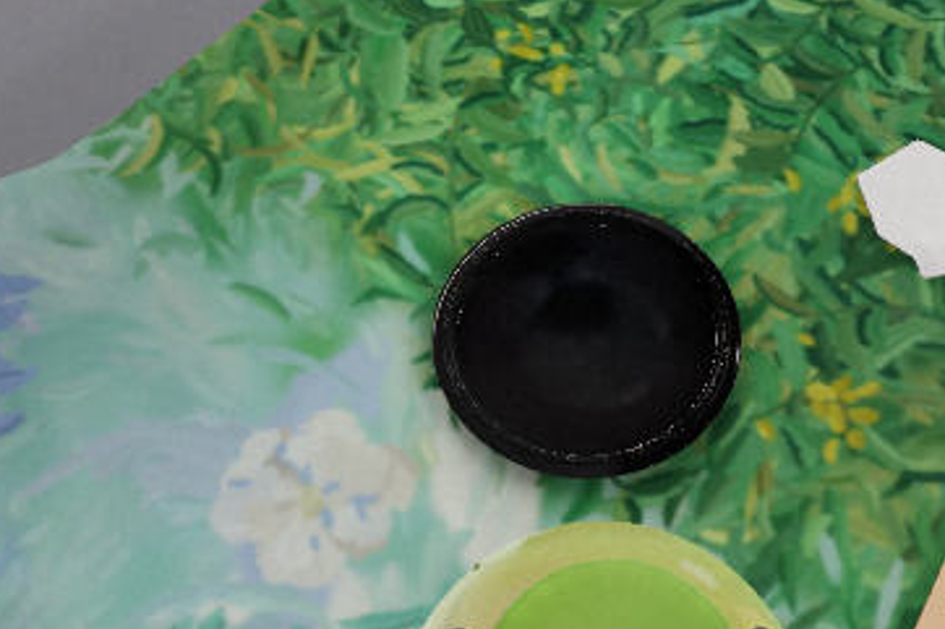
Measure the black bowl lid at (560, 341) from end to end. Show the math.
Physical size ≈ 12.9 cm
Edge pixels: (431, 341), (740, 341)
Size in pixels = 740 - 431 = 309 px
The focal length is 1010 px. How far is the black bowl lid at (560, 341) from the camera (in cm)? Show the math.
Distance from the camera = focal length · physical size / size in pixels = 1010 · 12.9 / 309 = 42.2 cm
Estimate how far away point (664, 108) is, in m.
0.50
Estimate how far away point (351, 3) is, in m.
0.52
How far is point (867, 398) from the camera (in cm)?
42.3
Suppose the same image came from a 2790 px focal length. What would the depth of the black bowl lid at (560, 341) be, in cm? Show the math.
Distance from the camera = focal length · physical size / size in pixels = 2790 · 12.9 / 309 = 116.5 cm
